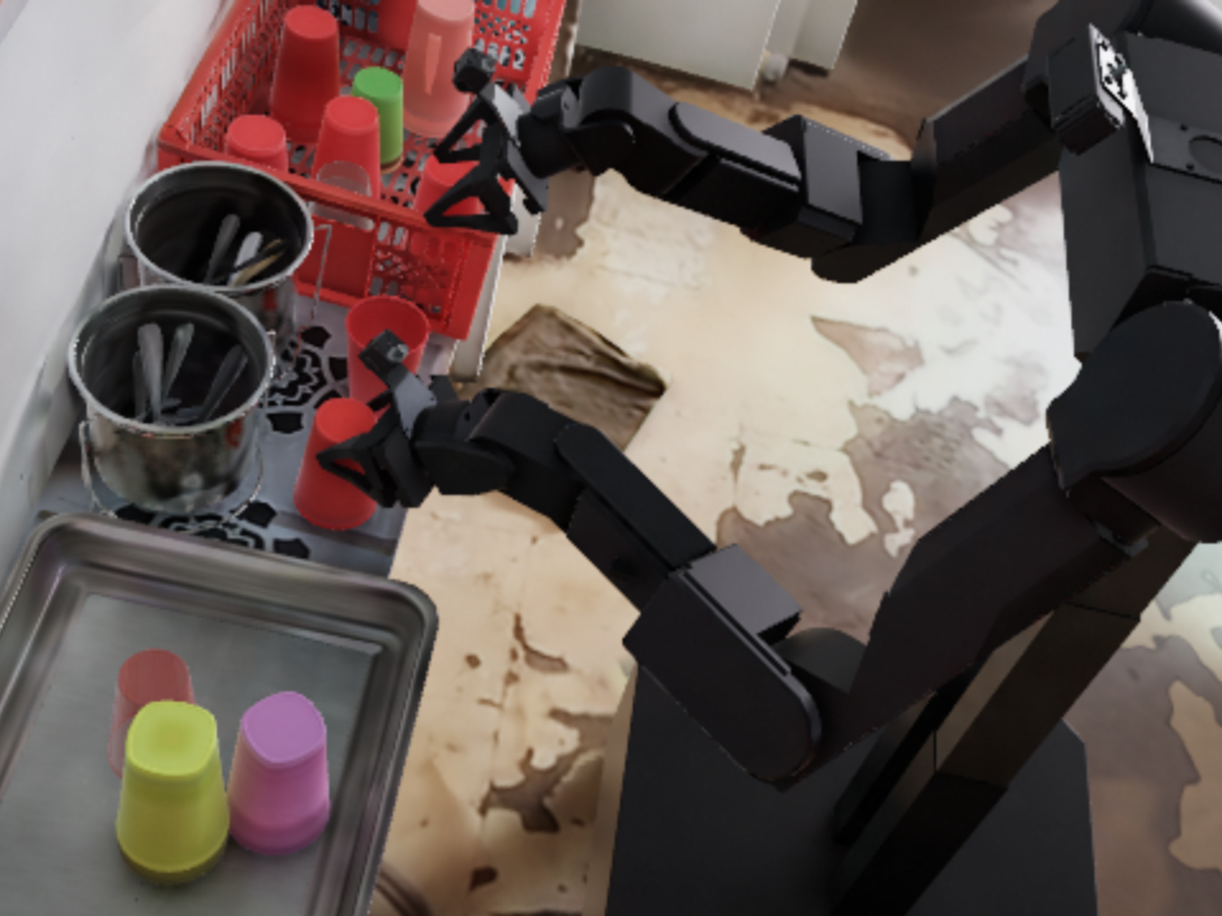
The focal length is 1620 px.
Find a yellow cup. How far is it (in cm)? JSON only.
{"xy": [172, 746], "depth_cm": 111.5}
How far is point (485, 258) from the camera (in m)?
1.53
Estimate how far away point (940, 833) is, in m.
1.72
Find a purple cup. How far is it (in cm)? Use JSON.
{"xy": [274, 810], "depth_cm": 119.7}
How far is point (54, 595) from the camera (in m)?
1.33
